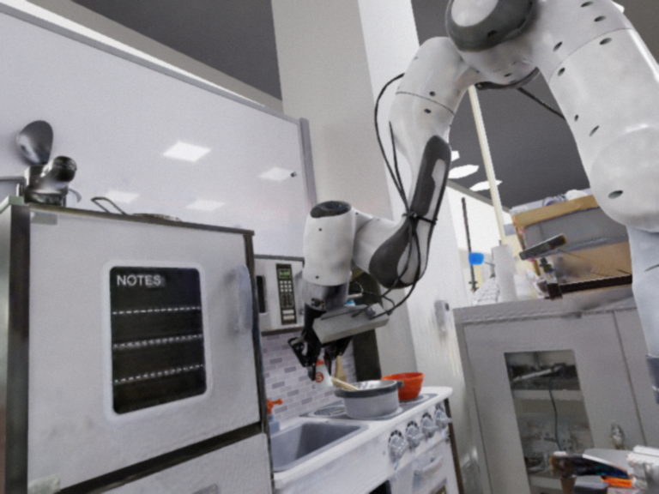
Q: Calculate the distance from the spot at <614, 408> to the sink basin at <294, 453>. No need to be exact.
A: 87 cm
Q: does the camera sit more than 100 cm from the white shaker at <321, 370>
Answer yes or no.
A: No
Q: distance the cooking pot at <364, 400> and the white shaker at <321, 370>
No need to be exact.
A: 13 cm
